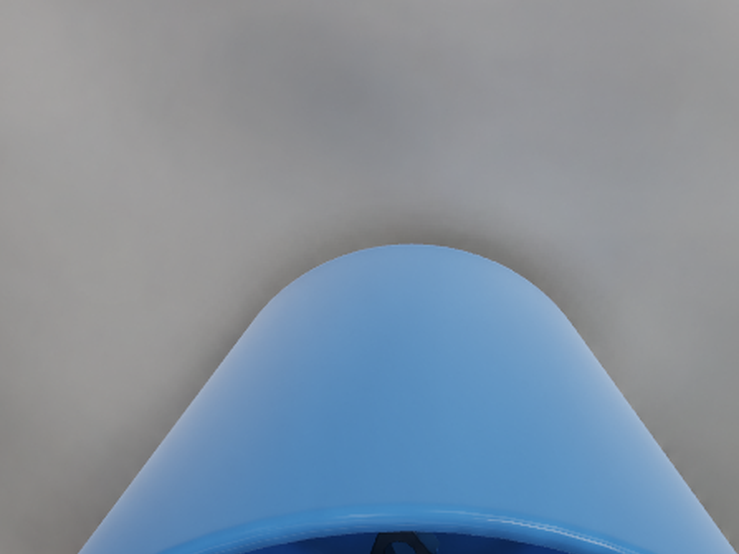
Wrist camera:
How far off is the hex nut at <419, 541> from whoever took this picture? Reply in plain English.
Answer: It's roughly 13.6 centimeters from the lens.
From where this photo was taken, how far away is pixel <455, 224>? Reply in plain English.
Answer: Maybe 13.8 centimeters.
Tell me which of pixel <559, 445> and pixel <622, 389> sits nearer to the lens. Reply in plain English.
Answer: Pixel <559, 445> is closer to the camera.
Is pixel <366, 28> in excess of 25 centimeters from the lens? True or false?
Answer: False
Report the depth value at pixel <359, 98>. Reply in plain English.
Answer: It's roughly 13.3 centimeters from the lens.
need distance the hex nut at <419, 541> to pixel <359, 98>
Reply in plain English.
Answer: Straight line: 5.7 centimeters.
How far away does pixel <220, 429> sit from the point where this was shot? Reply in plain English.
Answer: That's 7.8 centimeters.
